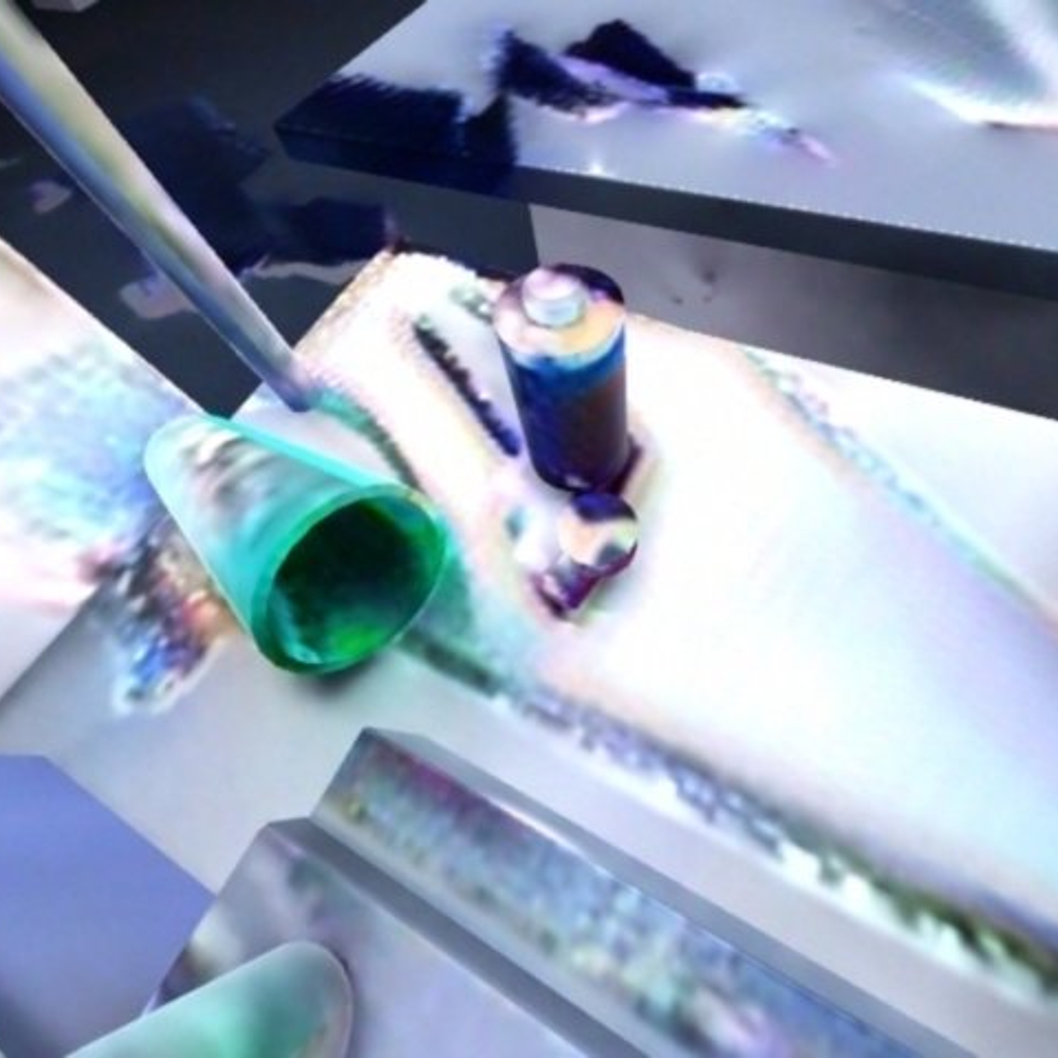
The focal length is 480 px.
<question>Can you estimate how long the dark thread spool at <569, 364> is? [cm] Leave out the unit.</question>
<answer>6.4</answer>
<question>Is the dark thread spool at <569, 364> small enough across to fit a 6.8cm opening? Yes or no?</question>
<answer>Yes</answer>
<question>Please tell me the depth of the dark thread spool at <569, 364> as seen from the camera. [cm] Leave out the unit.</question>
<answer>10.6</answer>
